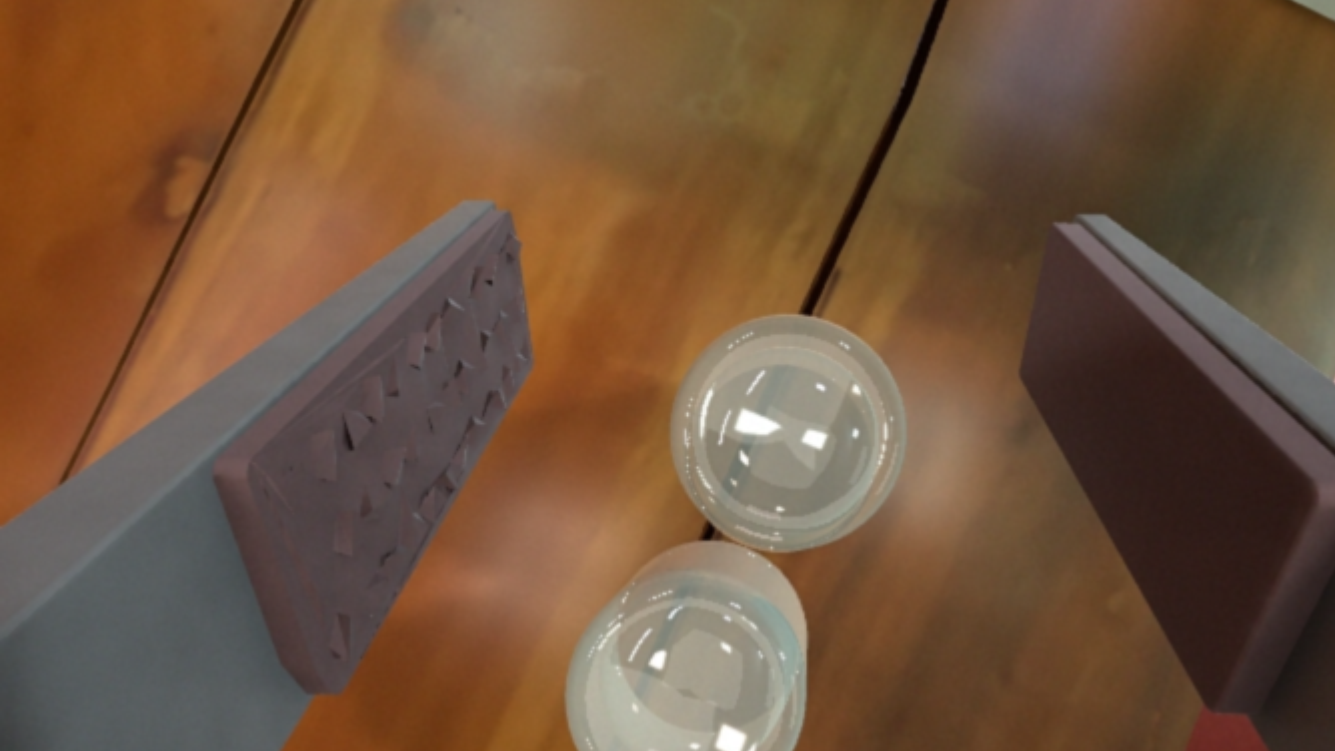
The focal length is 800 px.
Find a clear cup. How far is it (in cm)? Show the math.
Pixel: (801, 477)
Opposite edges: (704, 348), (872, 516)
Size in the image = √((872 − 704)² + (516 − 348)²) = 238 px
Actual size ≈ 4.1 cm
Distance = focal length × actual size / size in the image = 800 × 4.1 / 238 = 13.8 cm
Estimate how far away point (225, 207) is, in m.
0.207
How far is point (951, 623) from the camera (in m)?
0.204
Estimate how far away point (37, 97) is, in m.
0.208
